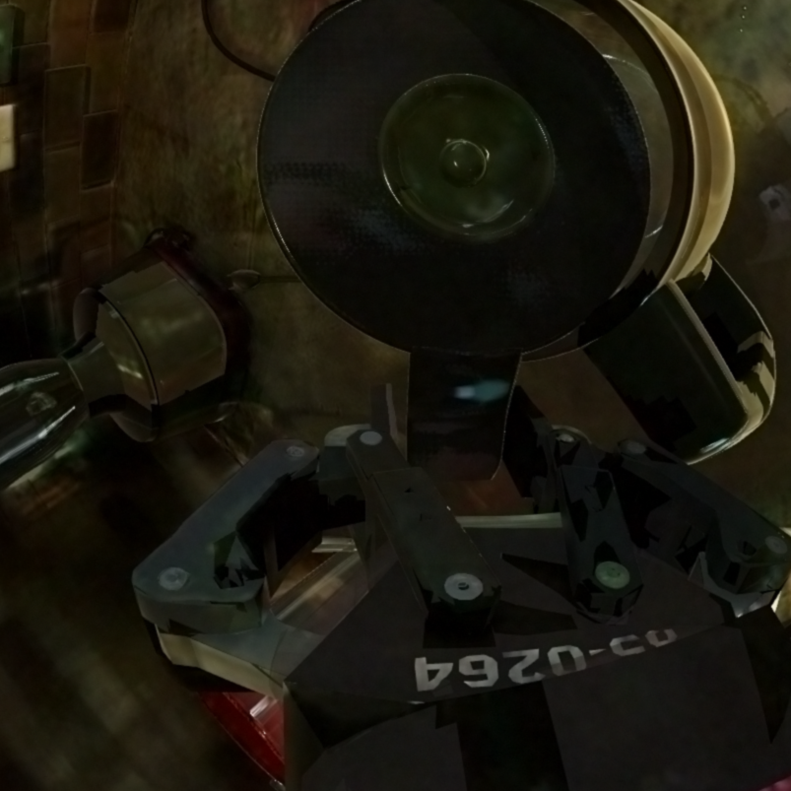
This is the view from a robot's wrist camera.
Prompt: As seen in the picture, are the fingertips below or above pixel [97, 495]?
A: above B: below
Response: A

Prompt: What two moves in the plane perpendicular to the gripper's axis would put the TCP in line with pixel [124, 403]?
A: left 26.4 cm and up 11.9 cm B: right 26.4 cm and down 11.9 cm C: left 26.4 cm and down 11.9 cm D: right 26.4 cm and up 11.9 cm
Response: C

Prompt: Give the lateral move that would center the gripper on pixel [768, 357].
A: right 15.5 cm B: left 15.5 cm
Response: A

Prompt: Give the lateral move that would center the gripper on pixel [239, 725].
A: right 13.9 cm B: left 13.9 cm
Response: B

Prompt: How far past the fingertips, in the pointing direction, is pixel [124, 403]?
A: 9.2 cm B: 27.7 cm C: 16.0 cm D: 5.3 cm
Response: B

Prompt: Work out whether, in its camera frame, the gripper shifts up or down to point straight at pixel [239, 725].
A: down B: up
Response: A

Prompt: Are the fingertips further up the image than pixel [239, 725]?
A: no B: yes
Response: B

